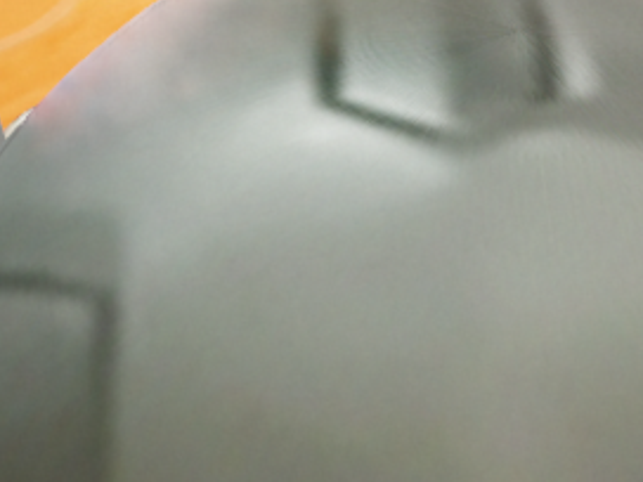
Is the spot at pixel x=100, y=242 at less than 3 cm from the camera? -> no
Is the spot at pixel x=374, y=213 at less than 5 cm from the camera? -> no
Is the spot at pixel x=632, y=81 at less than 10 cm from the camera? -> yes
